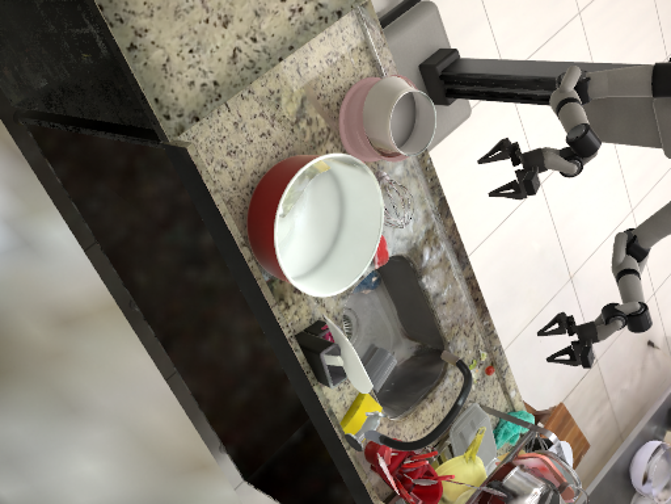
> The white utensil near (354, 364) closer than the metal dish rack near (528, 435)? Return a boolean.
True
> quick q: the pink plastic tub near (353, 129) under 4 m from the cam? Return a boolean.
True
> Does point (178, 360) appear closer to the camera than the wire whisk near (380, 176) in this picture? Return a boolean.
False
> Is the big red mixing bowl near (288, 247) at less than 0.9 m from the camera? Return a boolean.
False
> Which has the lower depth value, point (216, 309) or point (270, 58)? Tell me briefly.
Closer: point (270, 58)
